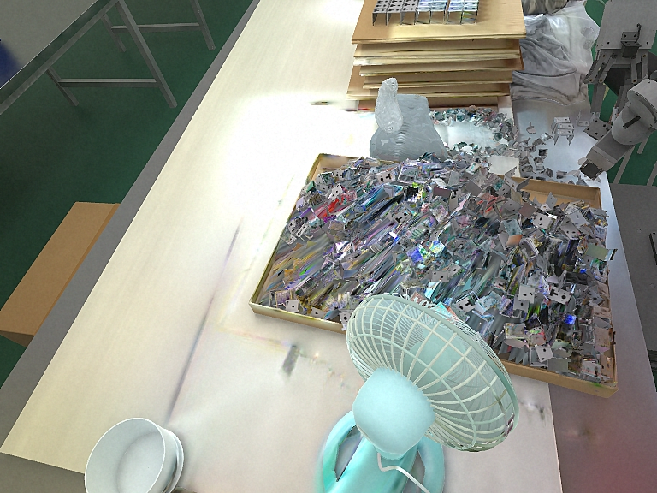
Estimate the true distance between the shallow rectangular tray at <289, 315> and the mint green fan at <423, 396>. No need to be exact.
roughly 0.37 m
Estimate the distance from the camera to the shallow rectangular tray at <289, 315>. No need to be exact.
roughly 0.75 m
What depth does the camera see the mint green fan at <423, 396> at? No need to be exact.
roughly 0.42 m
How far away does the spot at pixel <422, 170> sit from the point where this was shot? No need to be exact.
roughly 0.81 m
